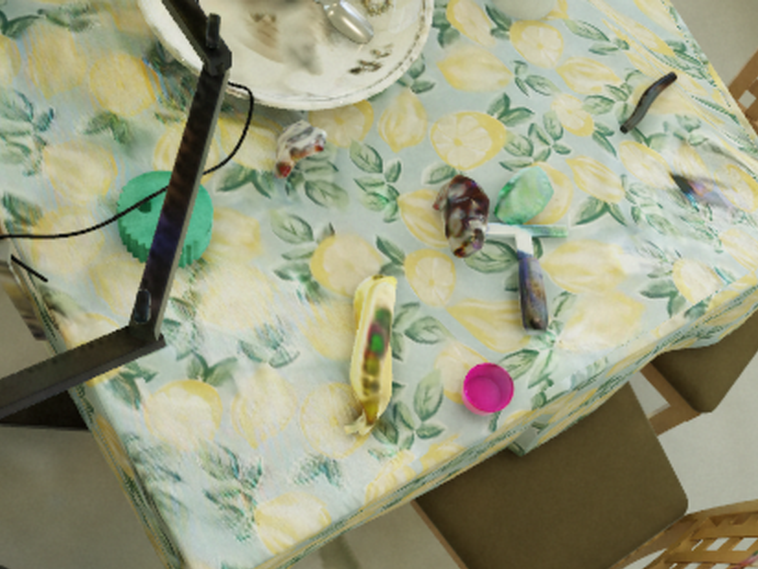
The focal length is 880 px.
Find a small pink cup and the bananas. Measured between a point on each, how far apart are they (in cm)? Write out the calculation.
Small pink cup: pixel (481, 391), depth ≈ 100.3 cm
Bananas: pixel (379, 304), depth ≈ 94.6 cm
Gap in the image plane ≈ 14.1 cm
Depth gap = 100.3 − 94.6 = 5.7 cm
Straight-line distance = √(gap in the image plane² + depth gap²) = √(14.1² + 5.7²) = 15.2 cm
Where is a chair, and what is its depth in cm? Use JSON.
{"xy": [606, 520], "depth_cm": 133.1}
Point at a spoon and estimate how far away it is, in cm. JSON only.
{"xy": [337, 8], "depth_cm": 105.0}
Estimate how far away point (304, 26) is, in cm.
105.8
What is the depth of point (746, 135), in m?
1.215
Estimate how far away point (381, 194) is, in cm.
103.8
